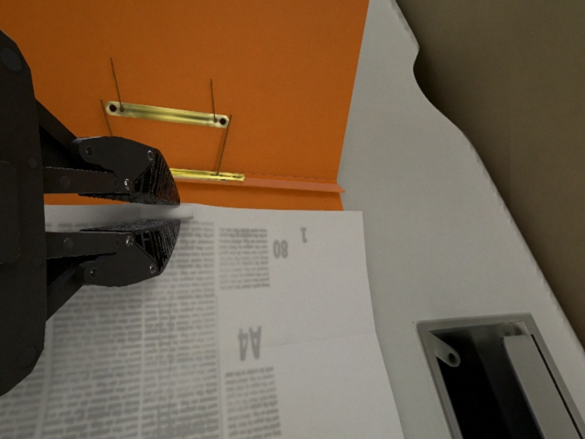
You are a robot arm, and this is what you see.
How far from the tips of my gripper is the yellow metal fastener strip seen at <205, 174>?
A: 0.8 centimetres
B: 3.5 centimetres
C: 7.3 centimetres
D: 1.7 centimetres
C: 7.3 centimetres
